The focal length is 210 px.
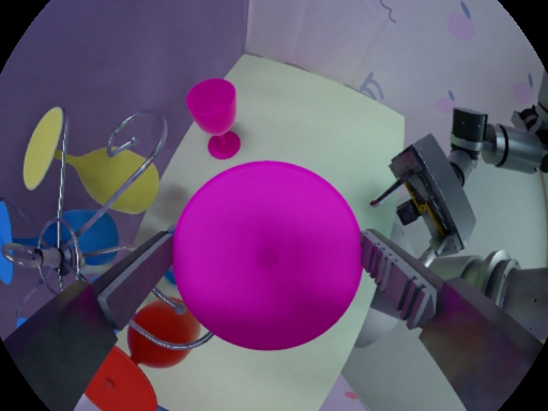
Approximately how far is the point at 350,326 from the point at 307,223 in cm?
42.7

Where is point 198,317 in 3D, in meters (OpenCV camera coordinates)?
(-0.029, 0.043, 0.069)

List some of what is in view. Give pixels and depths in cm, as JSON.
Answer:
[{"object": "pink wine glass", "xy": [286, 234], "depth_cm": 7.8}, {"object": "silver metal wine glass rack", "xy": [51, 258], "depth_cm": 7.6}]

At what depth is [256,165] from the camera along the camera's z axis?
0.082 m

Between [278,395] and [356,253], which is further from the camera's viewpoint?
[278,395]

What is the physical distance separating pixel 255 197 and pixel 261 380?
46.3 centimetres

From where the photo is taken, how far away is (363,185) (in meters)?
0.455

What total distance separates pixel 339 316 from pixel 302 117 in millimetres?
491

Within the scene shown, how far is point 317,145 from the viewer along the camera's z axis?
1.537 feet

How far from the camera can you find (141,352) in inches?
4.92

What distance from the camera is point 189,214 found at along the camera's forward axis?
0.078 m

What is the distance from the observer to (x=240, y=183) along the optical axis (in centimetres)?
8.1

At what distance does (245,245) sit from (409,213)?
0.237 meters

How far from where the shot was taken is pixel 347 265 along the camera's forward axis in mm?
75

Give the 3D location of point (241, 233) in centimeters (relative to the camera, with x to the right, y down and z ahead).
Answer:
(-1.2, 1.1, 7.8)

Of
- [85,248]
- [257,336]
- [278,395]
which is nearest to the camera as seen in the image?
[257,336]

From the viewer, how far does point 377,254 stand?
6.1 cm

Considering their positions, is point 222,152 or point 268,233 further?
point 222,152
